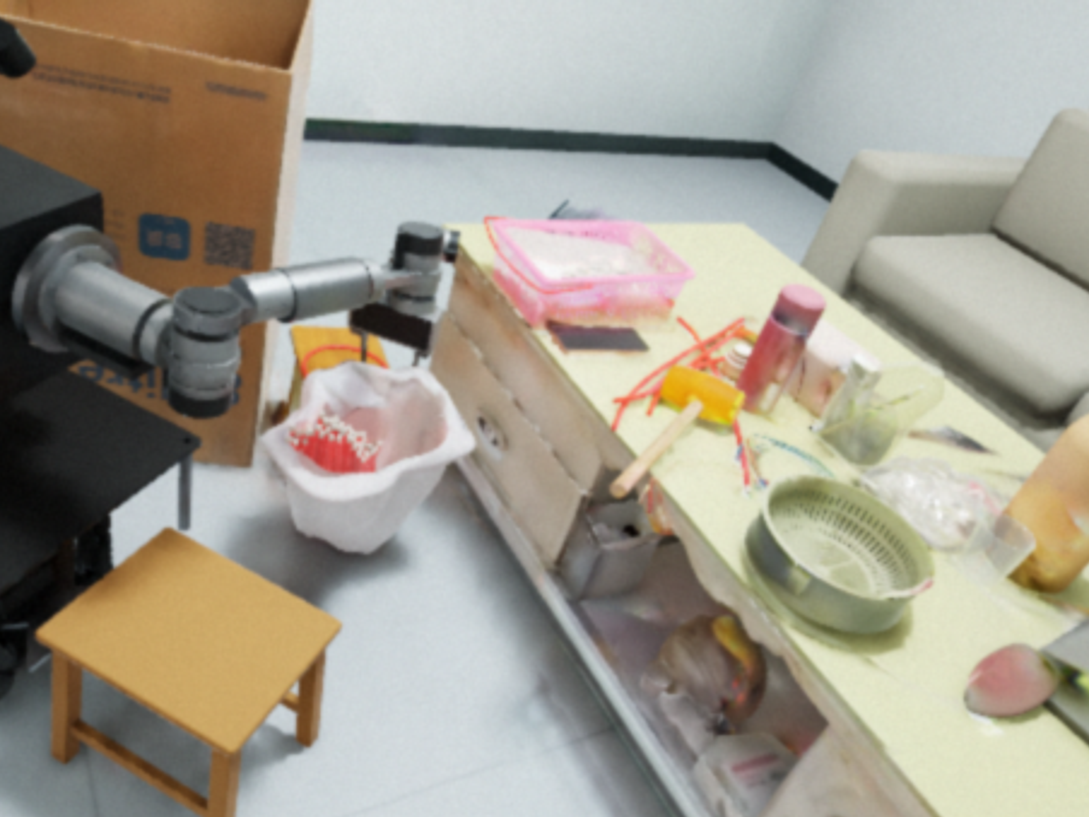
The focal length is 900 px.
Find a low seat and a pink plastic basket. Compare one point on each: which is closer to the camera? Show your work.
Low seat: pixel (184, 601), depth ≈ 119.3 cm
Pink plastic basket: pixel (557, 300), depth ≈ 148.6 cm
Comparison: 119.3 < 148.6
Closer: low seat
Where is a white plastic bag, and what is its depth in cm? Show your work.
Pixel: (430, 432)
Edges: (291, 515), (430, 371)
Span in pixels = √((430 - 291)² + (515 - 371)²) = 200 px
Real span ≈ 35.7 cm
Distance from the camera = focal length × real span / span in pixels = 900 × 35.7 / 200 = 160.7 cm
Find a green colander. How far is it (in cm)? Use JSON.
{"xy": [854, 577], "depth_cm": 118.7}
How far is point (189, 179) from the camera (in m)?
1.424
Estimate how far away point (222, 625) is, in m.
1.177
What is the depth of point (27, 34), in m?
1.272
